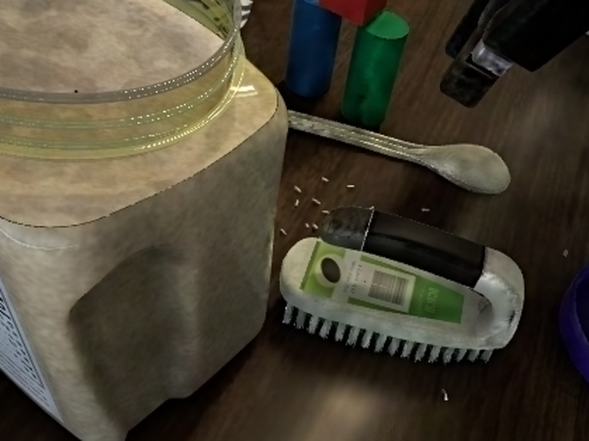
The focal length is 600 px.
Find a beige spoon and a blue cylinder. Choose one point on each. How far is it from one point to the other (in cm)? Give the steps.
Beige spoon: at (465, 160), depth ≈ 35.7 cm
Blue cylinder: at (309, 56), depth ≈ 36.2 cm
Gap in the image plane ≈ 11.2 cm
Depth gap = 36.2 - 35.7 = 0.5 cm
Total distance = sqrt(gap in the image plane^2 + depth gap^2) = sqrt(11.2^2 + 0.5^2) = 11.2 cm
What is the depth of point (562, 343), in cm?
30.5
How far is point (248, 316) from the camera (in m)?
0.244
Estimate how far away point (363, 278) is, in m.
0.268
